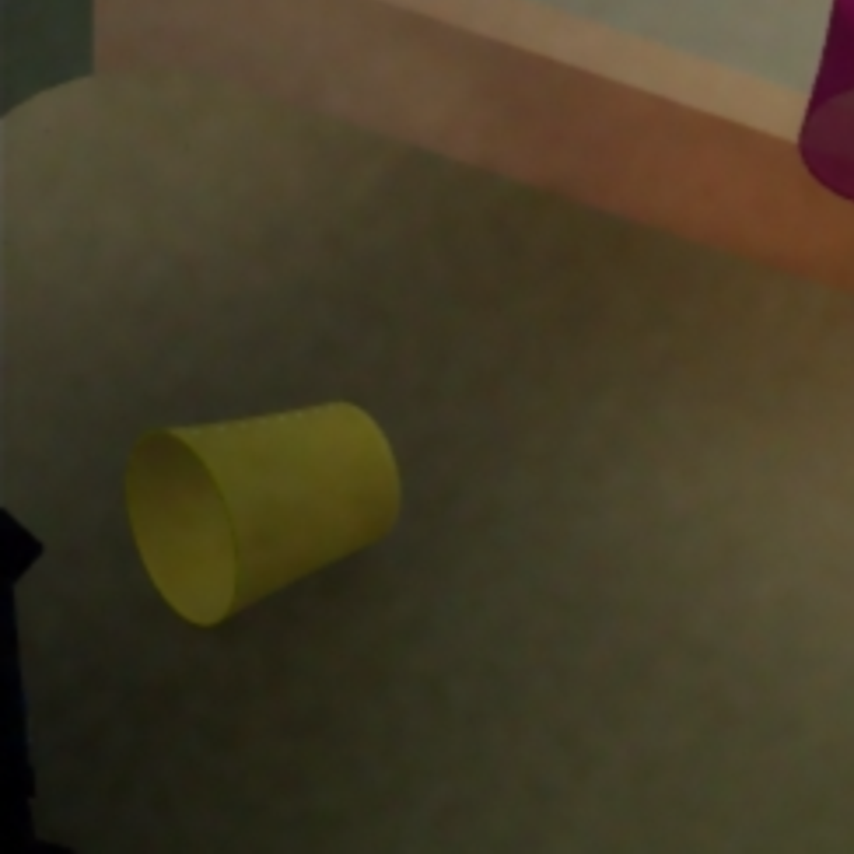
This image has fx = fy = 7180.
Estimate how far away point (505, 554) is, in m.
2.765
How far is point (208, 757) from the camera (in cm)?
267.1
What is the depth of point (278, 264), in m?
2.878
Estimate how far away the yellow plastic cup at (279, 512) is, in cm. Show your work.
True size: about 10.3 cm
Edge pixels: (134, 535), (398, 494)
Size in pixels = sqrt((398 - 134)^2 + (535 - 494)^2) = 267 px
Distance = focal length * true size / size in pixels = 7180 * 10.3 / 267 = 277.0 cm
